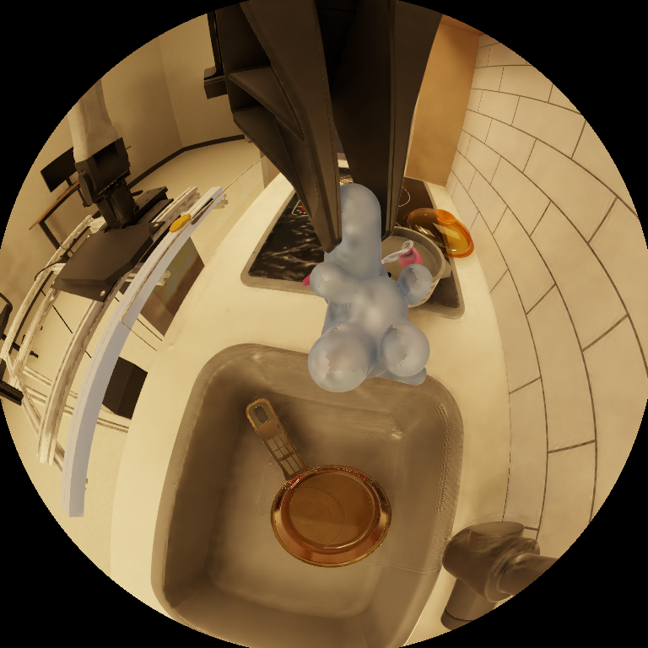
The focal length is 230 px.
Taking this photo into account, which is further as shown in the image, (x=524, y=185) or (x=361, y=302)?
(x=524, y=185)

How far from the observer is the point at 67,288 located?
18.7cm

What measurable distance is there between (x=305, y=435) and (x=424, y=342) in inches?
6.05

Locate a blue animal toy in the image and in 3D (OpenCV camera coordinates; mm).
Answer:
[348,283], at (8, -13, 72)

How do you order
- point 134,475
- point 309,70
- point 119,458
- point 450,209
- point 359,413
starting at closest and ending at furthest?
point 309,70 → point 134,475 → point 359,413 → point 450,209 → point 119,458

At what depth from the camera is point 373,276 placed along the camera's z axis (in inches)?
3.04

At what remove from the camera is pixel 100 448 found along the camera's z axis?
0.60 meters

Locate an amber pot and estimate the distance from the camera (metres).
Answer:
(306, 515), 0.139 metres

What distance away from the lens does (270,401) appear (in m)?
0.19

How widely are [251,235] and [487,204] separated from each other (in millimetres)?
258

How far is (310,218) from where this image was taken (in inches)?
2.70

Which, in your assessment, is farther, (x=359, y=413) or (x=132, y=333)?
(x=132, y=333)

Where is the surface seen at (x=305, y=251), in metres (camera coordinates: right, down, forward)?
(-0.016, -0.065, 0.197)

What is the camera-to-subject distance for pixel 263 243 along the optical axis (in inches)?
8.06

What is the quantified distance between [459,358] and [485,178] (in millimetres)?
209

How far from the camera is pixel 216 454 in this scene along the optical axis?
0.14 m

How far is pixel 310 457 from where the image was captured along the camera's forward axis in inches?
6.60

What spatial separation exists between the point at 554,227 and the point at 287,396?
0.25 m

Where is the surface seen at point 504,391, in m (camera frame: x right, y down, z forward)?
(0.136, 0.051, 0.131)
